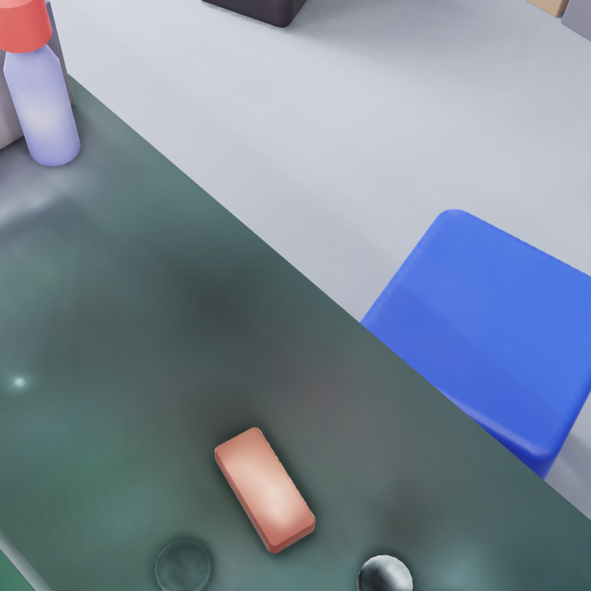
Question: Tell me if the red capped bottle at (45, 86) is nearer to the camera than 100 cm.
Answer: Yes.

Question: Tell me if the point at (154, 109) is nearer to the camera than 400 cm.
Answer: Yes.

Question: Tell me if the pinkish-red block at (253, 469) is nearer to the camera than 30 cm.
Answer: No.

Question: Tell me if the point at (72, 19) is nearer to the camera than 400 cm.
Answer: Yes.

Question: Tell me if the point at (456, 310) is nearer to the camera than 40 cm.
Answer: No.

